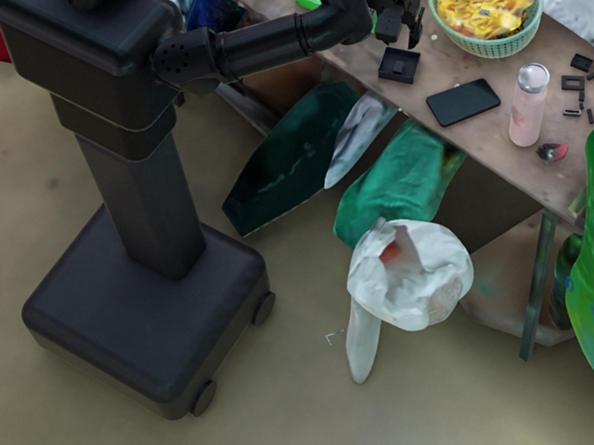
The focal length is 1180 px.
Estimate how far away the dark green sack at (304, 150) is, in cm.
317.2
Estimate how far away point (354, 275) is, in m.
2.65
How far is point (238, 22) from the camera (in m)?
3.54
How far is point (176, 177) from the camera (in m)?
2.64
